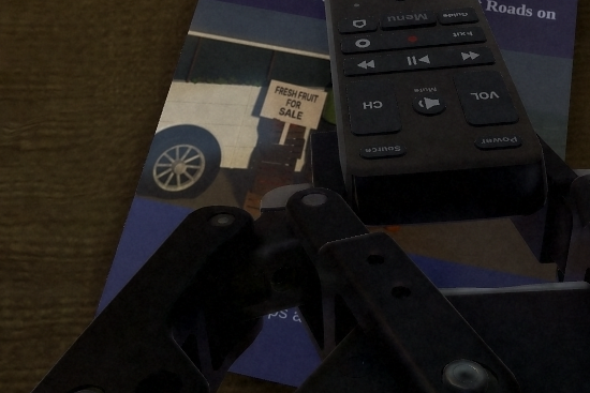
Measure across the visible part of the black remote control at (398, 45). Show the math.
True size ~ 4.3 cm
Opposite edges: (329, 52), (493, 36)
Apparent size = sqrt((493 - 329)**2 + (52 - 36)**2) = 165 px
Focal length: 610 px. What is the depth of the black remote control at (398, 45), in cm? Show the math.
Distance from the camera = focal length * true size / apparent size = 610 * 4.3 / 165 = 15.9 cm
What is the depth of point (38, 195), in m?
0.23
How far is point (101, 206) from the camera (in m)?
0.23
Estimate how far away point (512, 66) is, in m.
0.24
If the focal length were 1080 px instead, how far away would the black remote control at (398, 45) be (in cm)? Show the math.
Distance from the camera = focal length * true size / apparent size = 1080 * 4.3 / 165 = 28.1 cm
